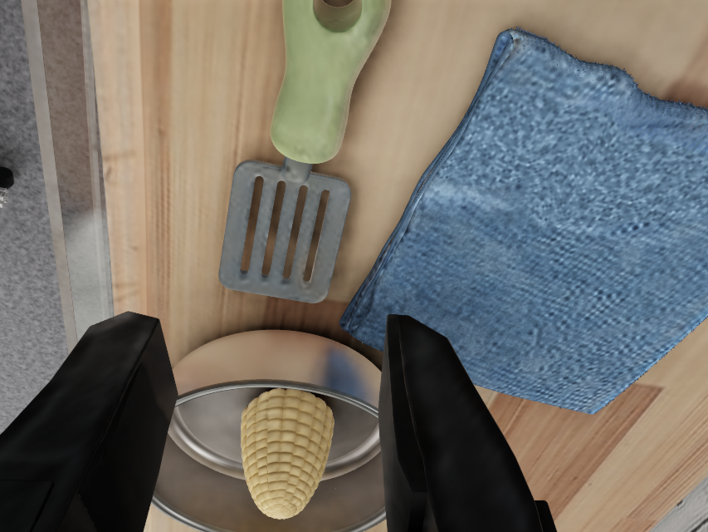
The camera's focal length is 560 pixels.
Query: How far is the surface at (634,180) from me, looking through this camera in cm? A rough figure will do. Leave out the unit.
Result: 15
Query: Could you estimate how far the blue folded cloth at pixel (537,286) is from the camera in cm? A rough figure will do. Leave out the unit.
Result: 17
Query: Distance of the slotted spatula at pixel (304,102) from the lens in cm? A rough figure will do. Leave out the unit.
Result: 12
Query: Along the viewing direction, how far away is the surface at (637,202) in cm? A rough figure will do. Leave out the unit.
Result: 16
